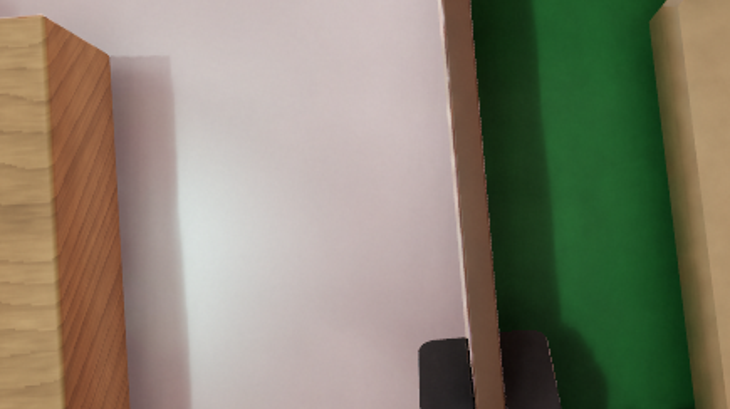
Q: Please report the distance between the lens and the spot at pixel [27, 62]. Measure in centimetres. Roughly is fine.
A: 18cm.
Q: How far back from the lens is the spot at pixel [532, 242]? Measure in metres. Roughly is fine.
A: 0.19m.
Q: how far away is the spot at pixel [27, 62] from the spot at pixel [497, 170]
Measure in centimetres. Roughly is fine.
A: 8cm.
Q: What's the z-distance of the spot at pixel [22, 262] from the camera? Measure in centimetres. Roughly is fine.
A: 18cm.
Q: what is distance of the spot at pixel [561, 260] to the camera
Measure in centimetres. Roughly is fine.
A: 19cm.
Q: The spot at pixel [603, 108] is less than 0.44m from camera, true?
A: Yes.
